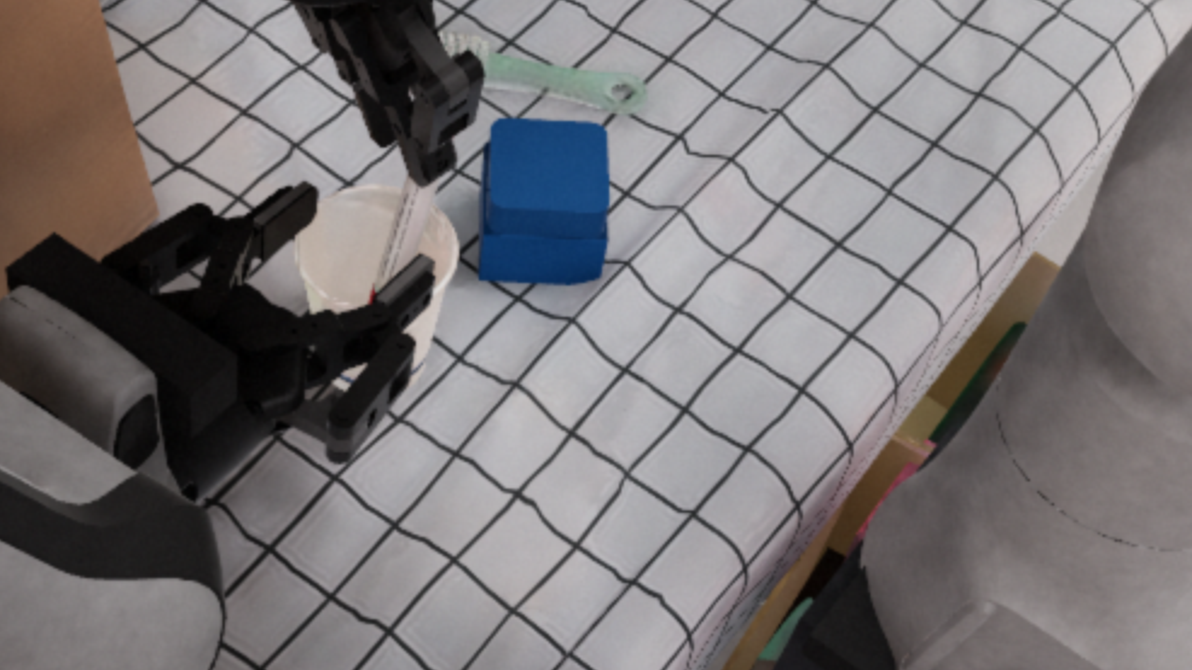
Prompt: Between the small blue box at column 557, row 235 and the light green brush at column 600, row 90, how far is it? Tell me briefly.
Response: Somewhere around 14 centimetres.

Prompt: The small blue box at column 557, row 235: how wide? Tell me briefly.
Response: Close to 7 centimetres.

